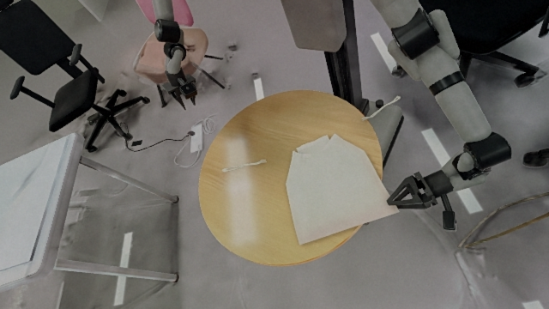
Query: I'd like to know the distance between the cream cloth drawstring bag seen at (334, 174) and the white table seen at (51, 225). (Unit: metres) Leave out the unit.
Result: 1.057
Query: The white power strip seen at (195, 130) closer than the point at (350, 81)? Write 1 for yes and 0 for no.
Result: 0
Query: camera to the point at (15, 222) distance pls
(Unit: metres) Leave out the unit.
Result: 1.067
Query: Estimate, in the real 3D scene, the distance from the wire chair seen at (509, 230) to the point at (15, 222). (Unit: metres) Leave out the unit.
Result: 1.885
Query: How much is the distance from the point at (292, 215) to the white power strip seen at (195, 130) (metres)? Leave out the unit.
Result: 1.546
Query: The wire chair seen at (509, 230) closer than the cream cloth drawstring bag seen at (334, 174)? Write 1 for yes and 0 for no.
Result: 0
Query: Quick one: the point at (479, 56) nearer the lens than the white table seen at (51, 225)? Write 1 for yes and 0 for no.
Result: 0
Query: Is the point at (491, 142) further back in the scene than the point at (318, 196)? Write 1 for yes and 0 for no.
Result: 0
